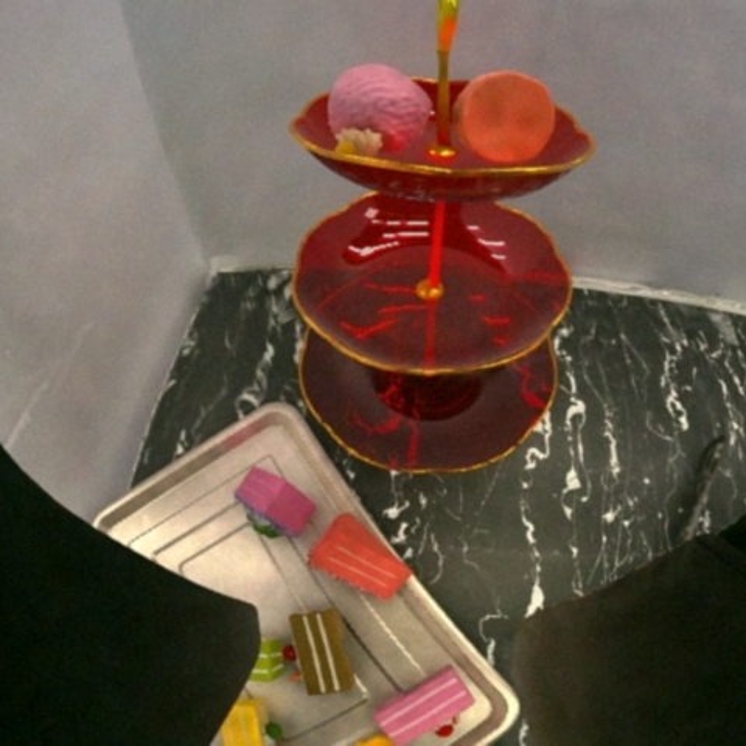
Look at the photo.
Q1. What's the hand-relative offset to the brown striped cake at (333, 662), in cm? Number only. Count left and down and forward as positive.
A1. (5.0, 15.5, 14.5)

Q2. Determine the displacement, expressed in the gripper frame, that brings the fingertips to the pink striped cake at (443, 689). [cm] Number only. Use signs: + is left and down and forward.
A2. (-2.6, 16.9, 13.3)

Q3. Tell me the gap between the fingertips and the red cake slice at (358, 557). [cm] Number only.
A3. 19.8

Q4. Estimate the sideways and vertical offset of the salmon pink round cake at (496, 122) from the gripper's line of sight. [cm] Number only. Count left and down as positive.
A4. (-4.9, -17.9)

Q5. How far left/right must the TCP travel to sit in line with the pink purple cake slice at (278, 507), in cm? Number only. Use signs: + is left.
A5. 9.3

